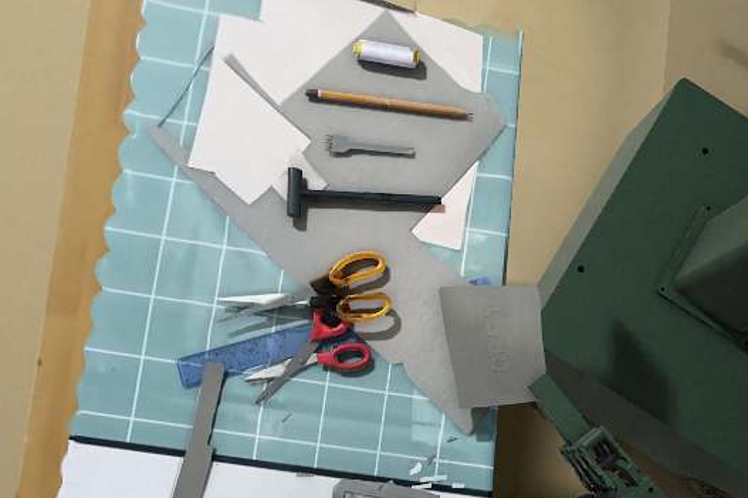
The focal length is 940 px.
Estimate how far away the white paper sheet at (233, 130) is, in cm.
100.0
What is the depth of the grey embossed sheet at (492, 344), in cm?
95.6
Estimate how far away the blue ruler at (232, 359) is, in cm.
93.3
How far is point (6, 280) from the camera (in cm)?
172.3
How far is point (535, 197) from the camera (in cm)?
188.1
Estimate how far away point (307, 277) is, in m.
0.962
